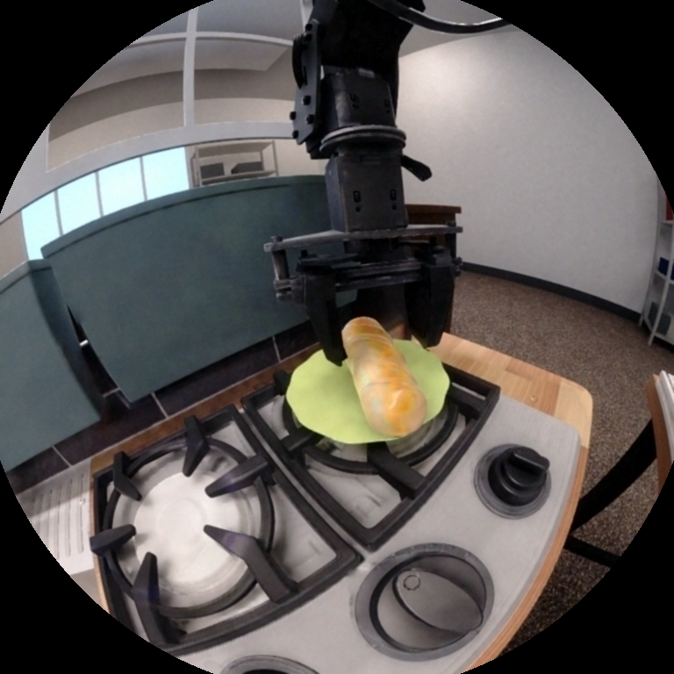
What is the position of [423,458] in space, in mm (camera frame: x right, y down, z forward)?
(44, 62, 110)

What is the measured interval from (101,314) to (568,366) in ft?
4.973

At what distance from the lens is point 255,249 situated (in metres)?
0.153

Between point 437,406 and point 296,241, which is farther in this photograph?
point 437,406

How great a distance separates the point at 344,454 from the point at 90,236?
18.9 centimetres

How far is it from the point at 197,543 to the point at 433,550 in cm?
11.1

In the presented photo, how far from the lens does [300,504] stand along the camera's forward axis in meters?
0.098

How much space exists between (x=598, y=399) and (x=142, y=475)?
1.399 m

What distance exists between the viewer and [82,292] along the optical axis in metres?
0.084

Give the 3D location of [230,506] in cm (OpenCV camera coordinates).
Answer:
(-5.5, 8.8, 9.9)

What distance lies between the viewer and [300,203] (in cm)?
15.6

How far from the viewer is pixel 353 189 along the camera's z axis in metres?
0.089

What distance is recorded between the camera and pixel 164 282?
4.74 inches

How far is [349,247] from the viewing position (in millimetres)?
100

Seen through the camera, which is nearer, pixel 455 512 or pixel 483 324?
pixel 455 512

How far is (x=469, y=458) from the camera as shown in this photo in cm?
11.5
